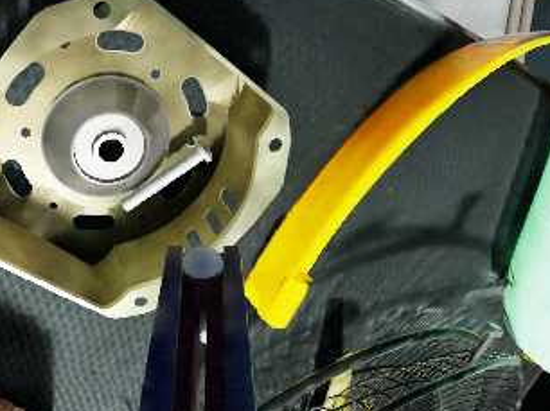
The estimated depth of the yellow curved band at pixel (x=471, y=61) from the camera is 21.9 centimetres.
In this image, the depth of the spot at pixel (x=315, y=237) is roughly 22.3 centimetres.
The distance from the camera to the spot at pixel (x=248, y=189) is 18.7 centimetres.
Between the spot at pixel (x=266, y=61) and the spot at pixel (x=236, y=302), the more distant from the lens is the spot at pixel (x=266, y=61).
